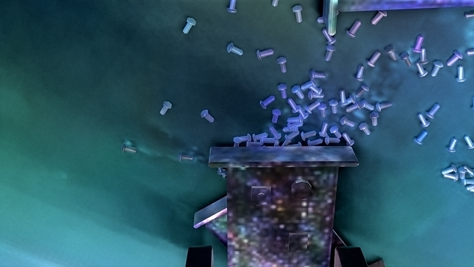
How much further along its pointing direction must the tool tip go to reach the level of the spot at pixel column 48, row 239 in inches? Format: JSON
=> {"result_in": 0.5}
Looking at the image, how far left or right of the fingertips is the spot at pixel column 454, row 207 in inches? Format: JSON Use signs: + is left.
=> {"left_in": -2.5}
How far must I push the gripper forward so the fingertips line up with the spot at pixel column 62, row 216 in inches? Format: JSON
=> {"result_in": 0.4}
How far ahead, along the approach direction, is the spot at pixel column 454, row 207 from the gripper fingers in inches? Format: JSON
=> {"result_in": 0.4}
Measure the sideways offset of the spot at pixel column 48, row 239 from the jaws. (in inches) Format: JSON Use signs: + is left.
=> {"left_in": 3.2}
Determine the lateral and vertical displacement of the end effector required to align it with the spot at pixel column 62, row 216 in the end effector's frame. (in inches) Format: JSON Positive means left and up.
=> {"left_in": 3.0, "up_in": 0.5}
